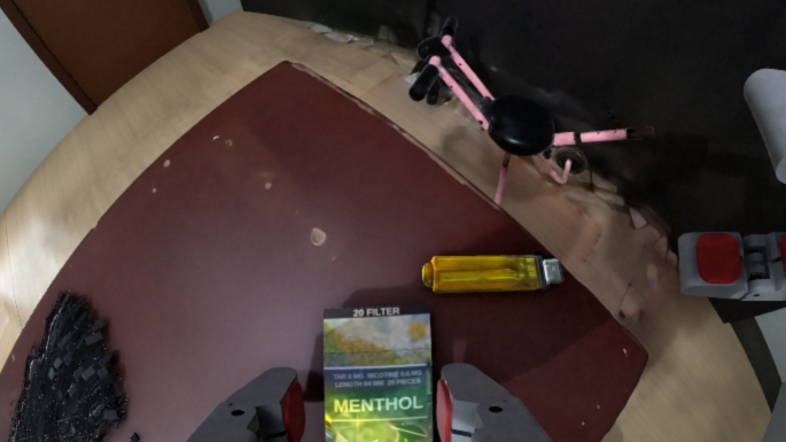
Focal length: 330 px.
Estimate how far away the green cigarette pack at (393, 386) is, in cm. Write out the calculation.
Real size ≈ 6.0 cm
Endpoints: (324, 388), (432, 385)
Apparent size = √((432 − 324)² + (388 − 385)²) = 108 px
Depth = focal length × real size / apparent size = 330 × 6.0 / 108 = 18.3 cm
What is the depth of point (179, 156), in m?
0.260
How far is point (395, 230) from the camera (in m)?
0.232
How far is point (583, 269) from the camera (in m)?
1.023
